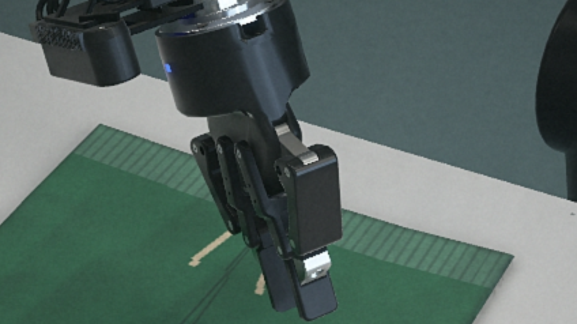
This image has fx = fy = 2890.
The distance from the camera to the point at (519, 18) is 3.11 m.
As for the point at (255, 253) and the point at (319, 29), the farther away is the point at (319, 29).
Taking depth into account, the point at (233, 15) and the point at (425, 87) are 1.52 m apart.
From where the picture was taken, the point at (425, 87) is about 3.04 m away.
